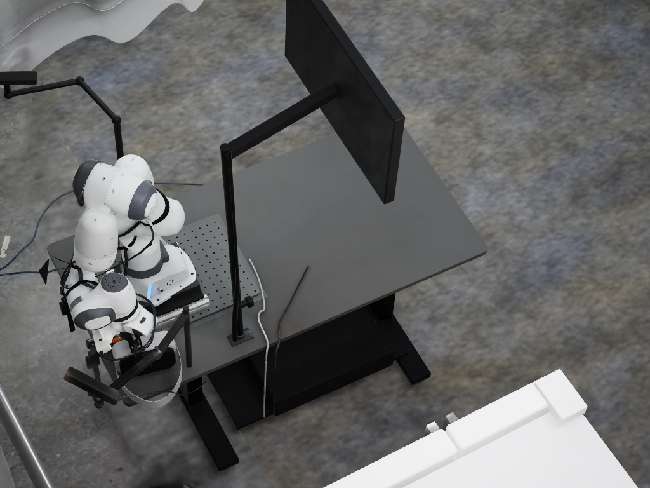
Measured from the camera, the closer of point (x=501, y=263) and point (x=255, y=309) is point (x=255, y=309).
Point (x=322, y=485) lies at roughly 4.97 m from the camera.
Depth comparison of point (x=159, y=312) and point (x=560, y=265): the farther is point (x=560, y=265).
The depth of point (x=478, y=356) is 5.28 m.
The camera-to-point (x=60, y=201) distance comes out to 5.58 m.
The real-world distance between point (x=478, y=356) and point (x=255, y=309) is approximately 1.14 m.
